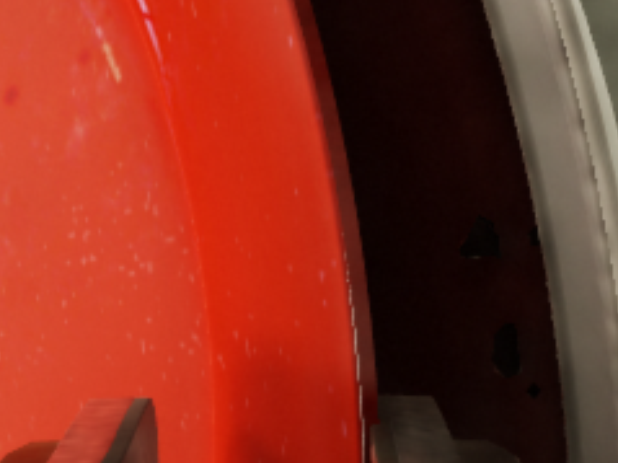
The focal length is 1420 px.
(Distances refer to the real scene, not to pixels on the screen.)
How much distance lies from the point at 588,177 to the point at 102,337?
98 millimetres

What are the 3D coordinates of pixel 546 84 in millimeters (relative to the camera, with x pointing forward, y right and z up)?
(110, 18, 11)

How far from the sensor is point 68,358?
197mm

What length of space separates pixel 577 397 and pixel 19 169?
0.113 metres

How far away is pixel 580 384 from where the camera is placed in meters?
0.111

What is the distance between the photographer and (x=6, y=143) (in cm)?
20.4

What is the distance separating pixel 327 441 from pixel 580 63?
45mm

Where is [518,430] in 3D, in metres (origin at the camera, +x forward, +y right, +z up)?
(0.177, 0.026, -0.025)

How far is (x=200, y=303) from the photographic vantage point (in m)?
0.173

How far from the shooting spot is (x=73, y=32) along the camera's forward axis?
190 mm

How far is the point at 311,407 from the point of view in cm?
13.6

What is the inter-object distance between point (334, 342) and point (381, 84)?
63 millimetres

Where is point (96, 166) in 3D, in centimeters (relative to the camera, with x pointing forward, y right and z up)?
(18.9, -2.8, 0.9)

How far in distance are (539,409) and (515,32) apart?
2.92 inches

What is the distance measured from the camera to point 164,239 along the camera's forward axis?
0.589ft

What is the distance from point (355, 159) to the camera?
18.9 centimetres

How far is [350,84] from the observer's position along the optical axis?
18.9cm
